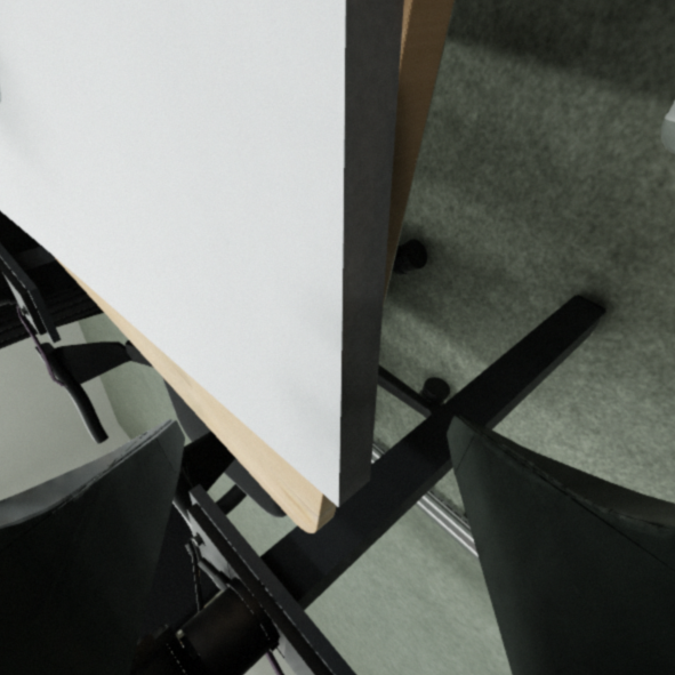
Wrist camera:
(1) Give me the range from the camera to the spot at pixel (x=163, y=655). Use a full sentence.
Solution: The spot at pixel (x=163, y=655) has a depth from the camera of 31.5 centimetres.
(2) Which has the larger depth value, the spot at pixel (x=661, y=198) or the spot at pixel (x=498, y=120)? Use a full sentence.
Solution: Depth comparison of the spot at pixel (x=661, y=198) and the spot at pixel (x=498, y=120): the farther is the spot at pixel (x=498, y=120).
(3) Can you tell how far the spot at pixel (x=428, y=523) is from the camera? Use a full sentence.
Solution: The range from the camera to the spot at pixel (x=428, y=523) is 137.3 centimetres.
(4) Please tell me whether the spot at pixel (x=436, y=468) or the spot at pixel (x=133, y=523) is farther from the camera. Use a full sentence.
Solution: In this photo, of the spot at pixel (x=436, y=468) and the spot at pixel (x=133, y=523), the more distant one is the spot at pixel (x=436, y=468).
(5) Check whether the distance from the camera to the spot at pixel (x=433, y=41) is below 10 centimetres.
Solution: nope
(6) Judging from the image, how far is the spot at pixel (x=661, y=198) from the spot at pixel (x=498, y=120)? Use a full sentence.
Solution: A string stretched from the spot at pixel (x=661, y=198) to the spot at pixel (x=498, y=120) would measure 26.1 centimetres.
